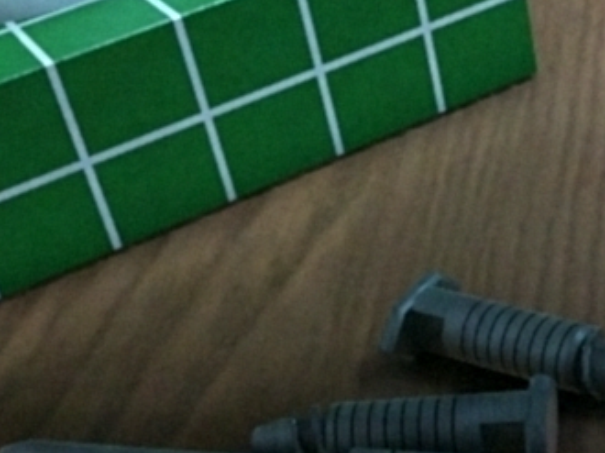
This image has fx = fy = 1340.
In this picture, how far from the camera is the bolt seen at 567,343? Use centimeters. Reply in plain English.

About 20.2 cm.

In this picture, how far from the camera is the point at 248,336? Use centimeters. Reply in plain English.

About 24.4 cm.

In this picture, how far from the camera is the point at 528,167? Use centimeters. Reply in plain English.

About 27.4 cm.

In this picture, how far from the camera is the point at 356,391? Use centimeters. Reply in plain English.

About 22.2 cm.

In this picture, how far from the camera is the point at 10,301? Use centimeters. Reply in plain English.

About 27.5 cm.

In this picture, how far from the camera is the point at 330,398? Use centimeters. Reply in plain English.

About 22.2 cm.

